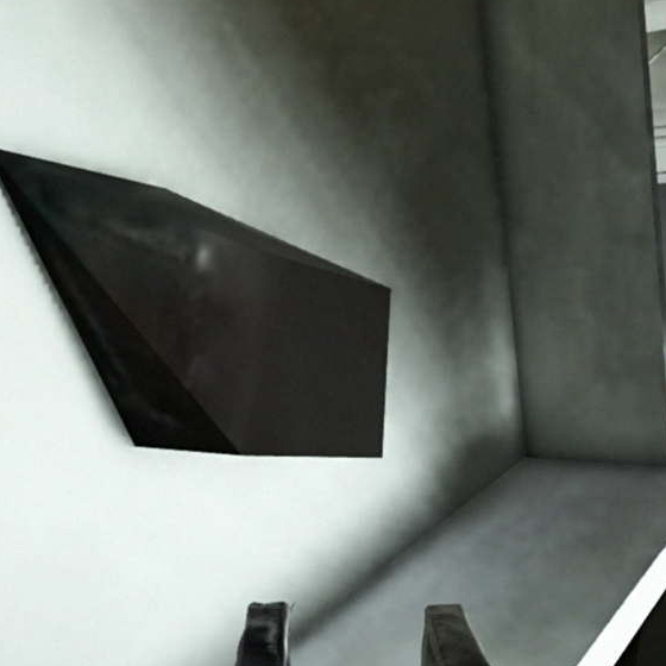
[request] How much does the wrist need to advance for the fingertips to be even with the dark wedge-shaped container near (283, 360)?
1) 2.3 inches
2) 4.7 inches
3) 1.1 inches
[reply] 2) 4.7 inches
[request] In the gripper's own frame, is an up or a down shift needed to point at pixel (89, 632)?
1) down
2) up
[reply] 1) down
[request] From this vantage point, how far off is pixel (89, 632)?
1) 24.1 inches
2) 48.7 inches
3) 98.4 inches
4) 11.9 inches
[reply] 4) 11.9 inches
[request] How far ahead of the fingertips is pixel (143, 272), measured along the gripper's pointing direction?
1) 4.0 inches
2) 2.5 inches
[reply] 1) 4.0 inches
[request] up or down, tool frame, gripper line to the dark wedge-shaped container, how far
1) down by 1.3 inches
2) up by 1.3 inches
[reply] 2) up by 1.3 inches
